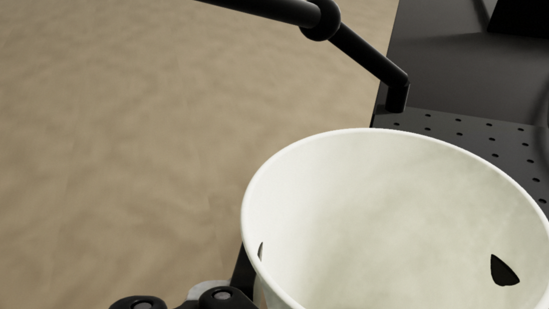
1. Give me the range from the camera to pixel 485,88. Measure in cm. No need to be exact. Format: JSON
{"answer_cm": 53}
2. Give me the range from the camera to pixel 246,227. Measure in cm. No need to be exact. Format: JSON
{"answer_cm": 12}
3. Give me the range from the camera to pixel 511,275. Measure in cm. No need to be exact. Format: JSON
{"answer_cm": 13}
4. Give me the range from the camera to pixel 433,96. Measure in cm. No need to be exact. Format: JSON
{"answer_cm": 51}
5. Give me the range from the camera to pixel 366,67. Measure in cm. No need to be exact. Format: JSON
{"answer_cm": 42}
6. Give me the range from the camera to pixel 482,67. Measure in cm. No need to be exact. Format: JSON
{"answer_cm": 58}
